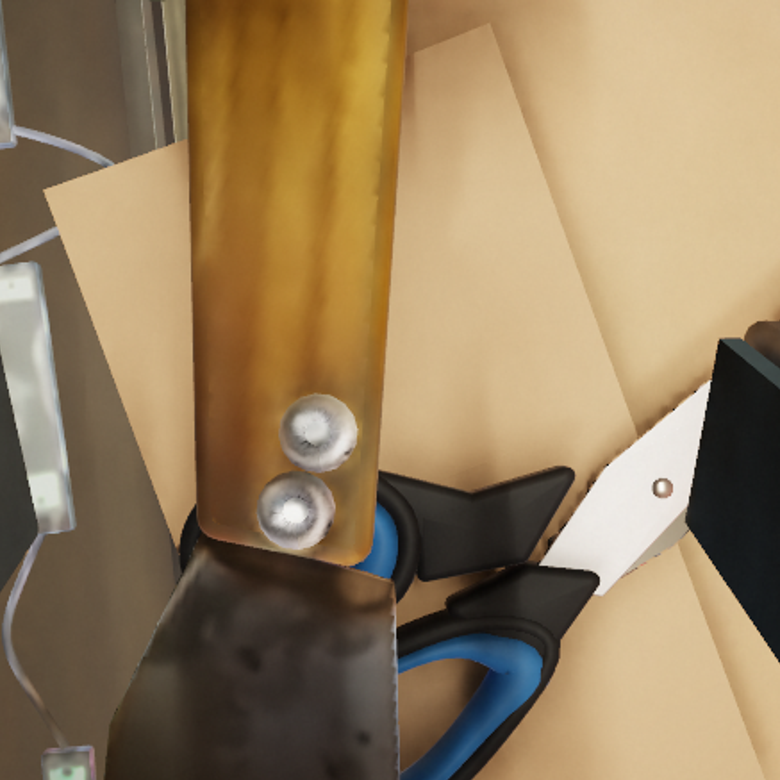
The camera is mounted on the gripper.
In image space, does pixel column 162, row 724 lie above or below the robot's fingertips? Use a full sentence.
In the camera image, pixel column 162, row 724 is below the robot's fingertips.
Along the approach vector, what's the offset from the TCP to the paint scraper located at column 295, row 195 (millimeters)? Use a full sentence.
In the gripper's forward direction, the gap from the tips to the paint scraper located at column 295, row 195 measures 58 millimeters.
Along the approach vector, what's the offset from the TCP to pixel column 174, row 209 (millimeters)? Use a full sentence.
In the gripper's forward direction, the gap from the tips to pixel column 174, row 209 measures 115 millimeters.
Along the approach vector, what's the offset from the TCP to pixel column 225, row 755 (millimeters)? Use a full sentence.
In the gripper's forward direction, the gap from the tips to pixel column 225, row 755 measures 27 millimeters.
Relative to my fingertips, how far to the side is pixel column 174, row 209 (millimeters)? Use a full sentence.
The TCP must translate sideways to align with pixel column 174, row 209, by 42 millimeters left.
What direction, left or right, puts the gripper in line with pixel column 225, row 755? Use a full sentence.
With respect to the fingers, pixel column 225, row 755 is located on the left.
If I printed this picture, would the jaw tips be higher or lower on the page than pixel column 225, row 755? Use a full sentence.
The jaw tips are higher in the picture.
